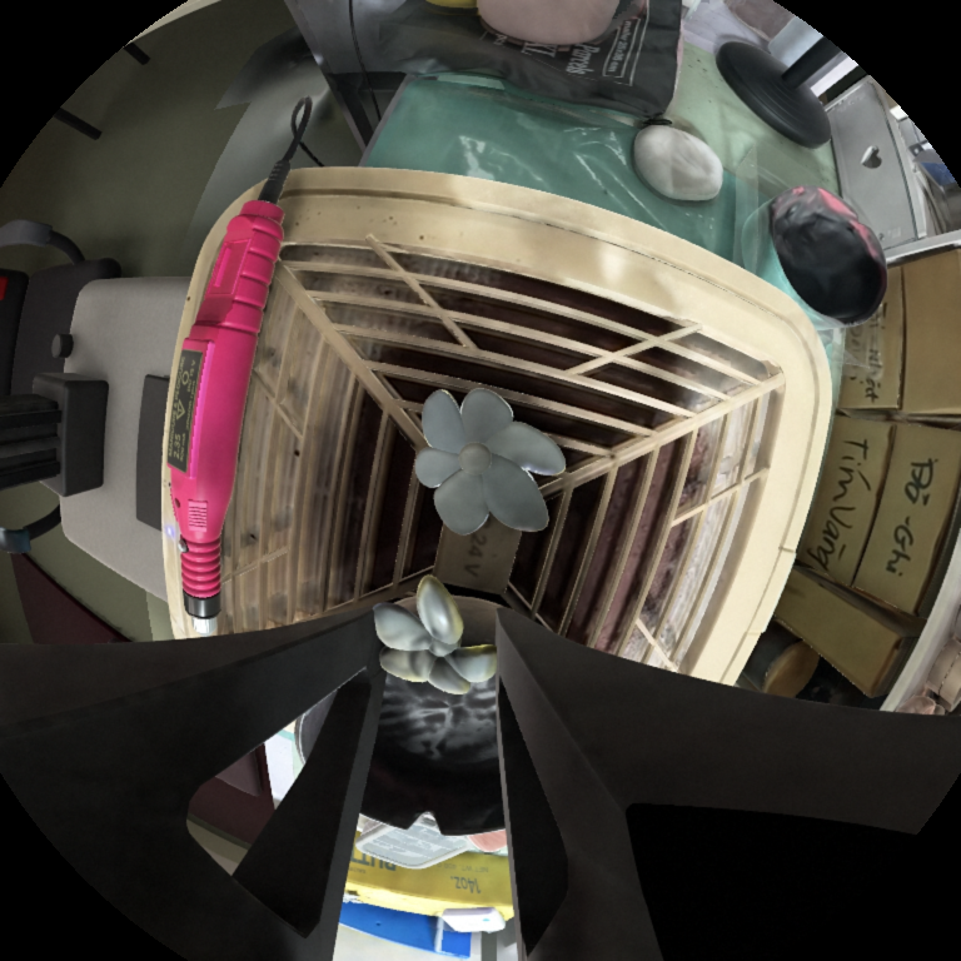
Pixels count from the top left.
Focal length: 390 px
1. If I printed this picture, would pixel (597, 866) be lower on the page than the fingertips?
Yes.
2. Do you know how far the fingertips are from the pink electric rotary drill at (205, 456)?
About 76 millimeters.
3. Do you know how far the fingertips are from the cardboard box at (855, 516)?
About 235 millimeters.
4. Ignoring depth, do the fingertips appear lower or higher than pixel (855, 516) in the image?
Lower.
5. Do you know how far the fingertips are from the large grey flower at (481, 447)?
About 45 millimeters.
